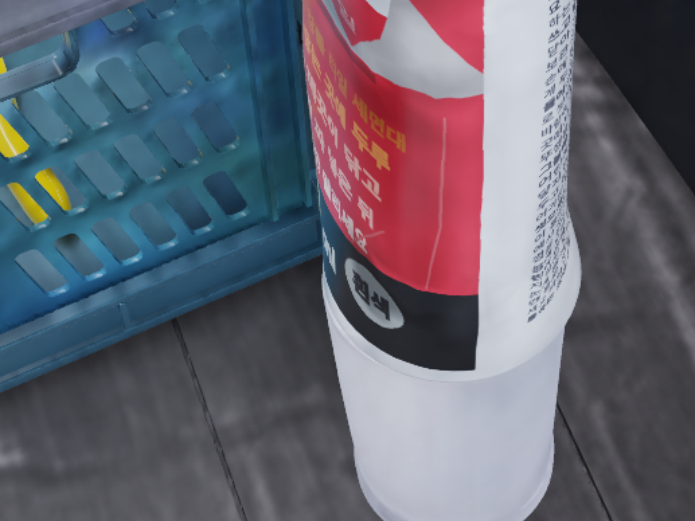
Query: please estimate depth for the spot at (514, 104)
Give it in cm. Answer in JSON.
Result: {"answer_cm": 20.4}
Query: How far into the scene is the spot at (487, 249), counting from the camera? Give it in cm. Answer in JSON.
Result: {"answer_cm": 22.4}
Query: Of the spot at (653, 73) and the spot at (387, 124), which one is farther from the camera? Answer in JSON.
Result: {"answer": "spot at (653, 73)"}
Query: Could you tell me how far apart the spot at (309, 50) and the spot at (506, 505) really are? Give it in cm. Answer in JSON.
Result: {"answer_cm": 9.0}
